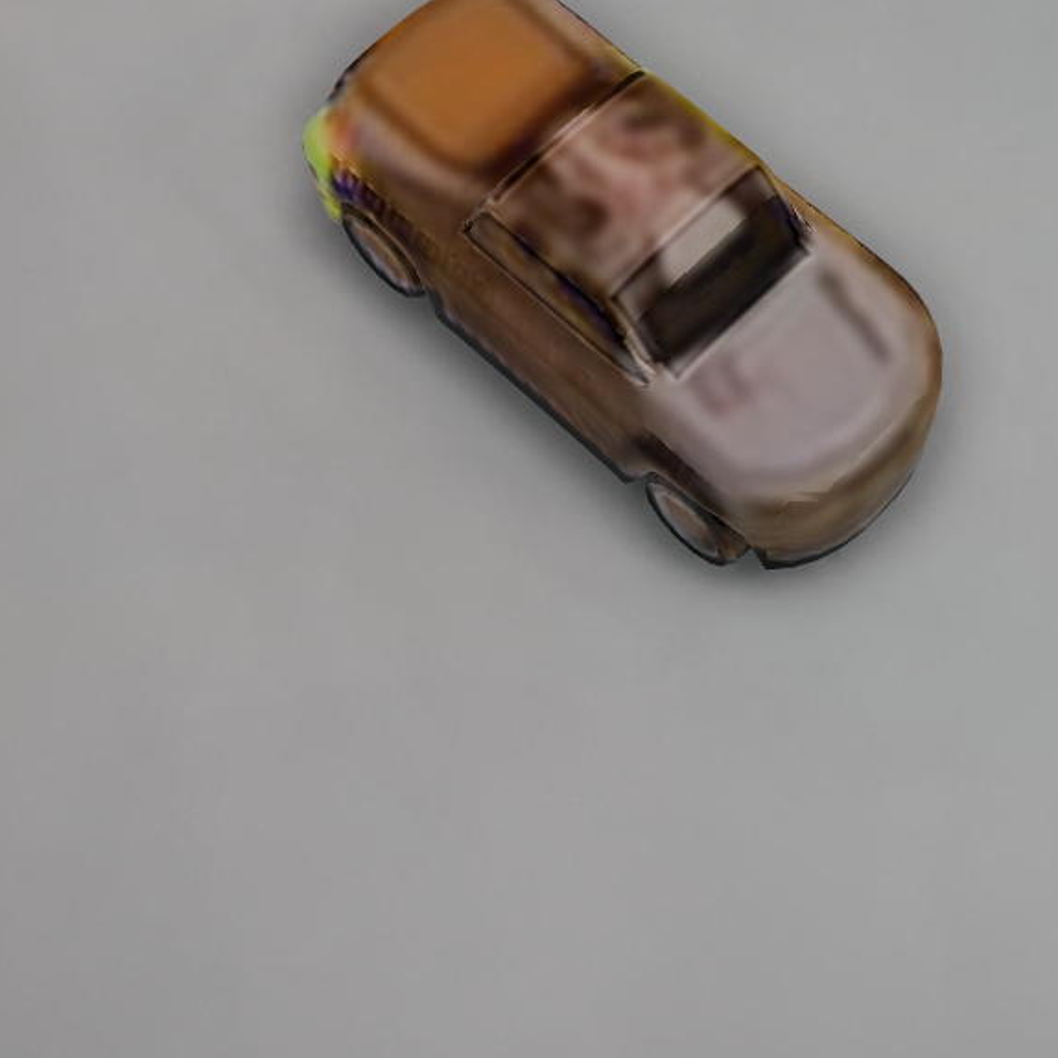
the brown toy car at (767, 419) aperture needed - 31 millimeters
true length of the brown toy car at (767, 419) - 64 millimeters
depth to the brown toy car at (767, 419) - 157 millimeters
